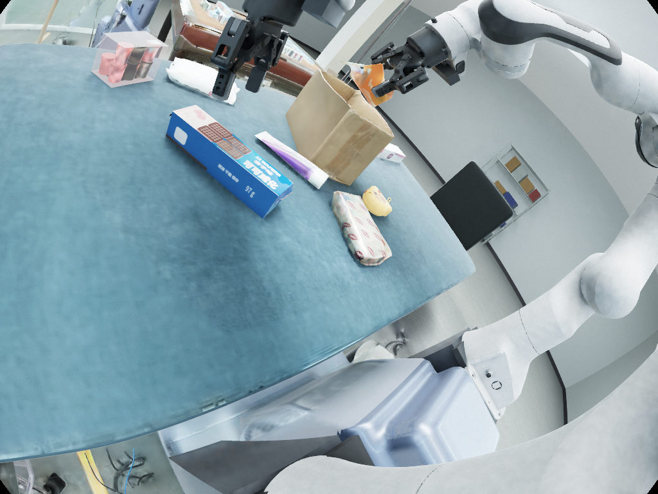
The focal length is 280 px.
Q1. How far is the clear box at <114, 69> from me, looking through this camera?
A) 5.8 cm B) 17.4 cm C) 30.1 cm D) 10.1 cm
A1. C

Q2. How far is the blue cookie box at <253, 193> from me, looking through this camera?
A) 76.2 cm B) 36.8 cm C) 17.7 cm D) 8.6 cm
A2. B

Q3. How far is the cardboard box at <337, 136> from me, looking through this camera?
A) 50.2 cm B) 25.1 cm
A3. A

Q4. How far is the yellow tape measure at <373, 206> from me, looking through this camera?
A) 38.6 cm B) 60.0 cm
A4. B

Q5. How far is the surface at <612, 259> from me, looking through this camera?
A) 45.9 cm B) 17.7 cm C) 11.0 cm D) 28.5 cm
A5. D

